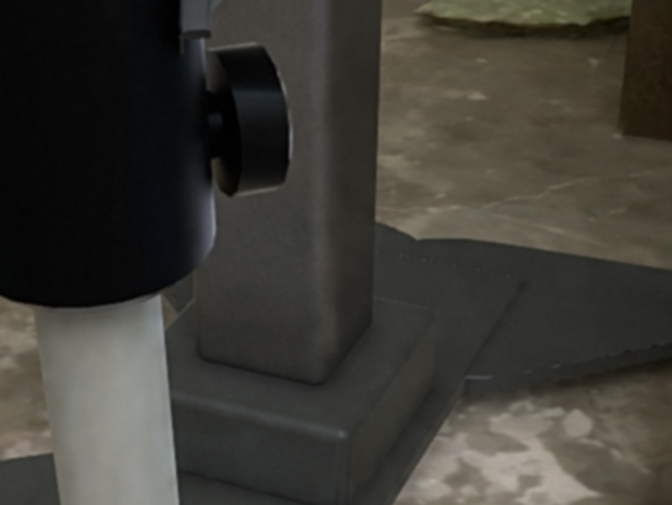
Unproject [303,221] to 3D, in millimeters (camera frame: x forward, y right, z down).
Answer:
(1218, -25, -23)

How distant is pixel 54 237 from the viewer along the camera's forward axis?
29.6 centimetres

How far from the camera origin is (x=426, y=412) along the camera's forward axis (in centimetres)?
139.7

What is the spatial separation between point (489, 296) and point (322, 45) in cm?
49.8

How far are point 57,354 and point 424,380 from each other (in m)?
1.09

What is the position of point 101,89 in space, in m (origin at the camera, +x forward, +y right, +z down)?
(0.282, -0.041, -0.029)

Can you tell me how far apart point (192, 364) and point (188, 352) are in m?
0.02

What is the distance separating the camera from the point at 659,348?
151.5cm

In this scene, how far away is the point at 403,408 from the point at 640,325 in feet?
0.99

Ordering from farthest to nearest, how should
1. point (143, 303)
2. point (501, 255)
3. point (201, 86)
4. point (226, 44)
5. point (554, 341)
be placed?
point (501, 255) > point (554, 341) > point (226, 44) > point (143, 303) > point (201, 86)

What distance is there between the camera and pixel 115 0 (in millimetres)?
276

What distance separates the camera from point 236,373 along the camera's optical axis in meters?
1.30

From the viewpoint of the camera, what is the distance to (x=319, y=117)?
1177 millimetres

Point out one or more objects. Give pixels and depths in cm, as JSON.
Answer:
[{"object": "fan stand", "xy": [67, 80], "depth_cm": 28.0}]

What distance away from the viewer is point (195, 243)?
1.028 ft

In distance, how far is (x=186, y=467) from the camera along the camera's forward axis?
1303 millimetres

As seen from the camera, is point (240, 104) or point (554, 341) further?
point (554, 341)
